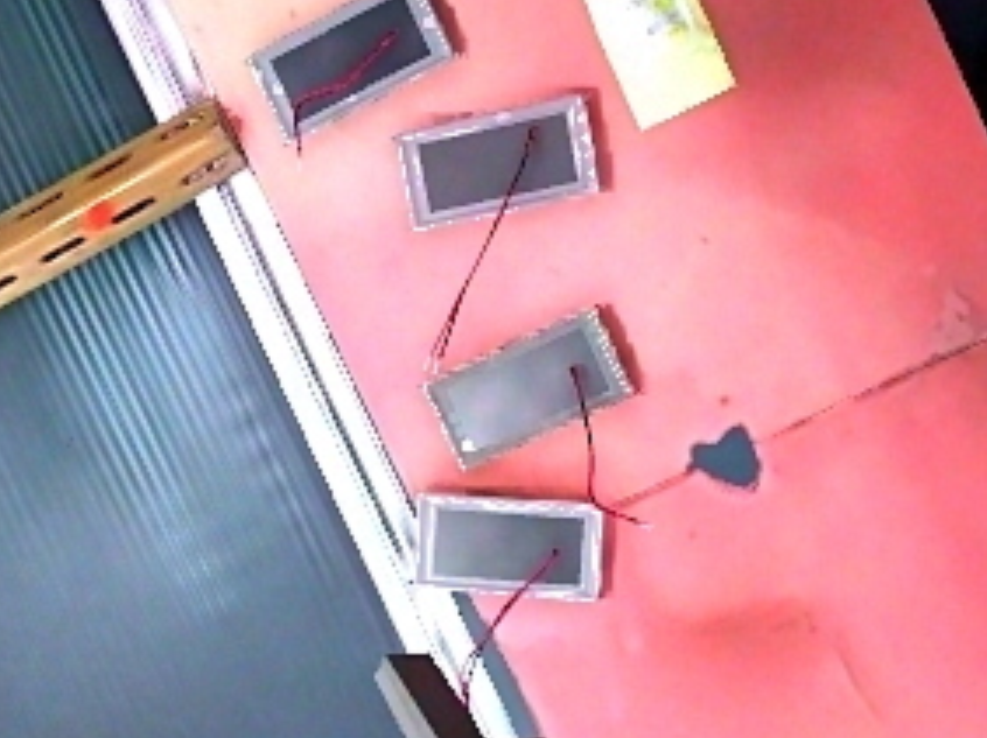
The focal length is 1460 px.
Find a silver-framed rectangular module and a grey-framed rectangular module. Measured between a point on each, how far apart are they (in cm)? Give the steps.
Silver-framed rectangular module: at (540, 379), depth ~ 85.6 cm
Grey-framed rectangular module: at (330, 57), depth ~ 85.7 cm
Offset across the image ~ 22.6 cm
Depth offset = 85.7 - 85.6 = 0.1 cm
Total distance = sqrt(offset across the image**2 + depth offset**2) = sqrt(22.6**2 + 0.1**2) = 22.6 cm
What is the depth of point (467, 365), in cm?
86.1
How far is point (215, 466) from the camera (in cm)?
91.4
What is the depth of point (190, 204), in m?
0.900
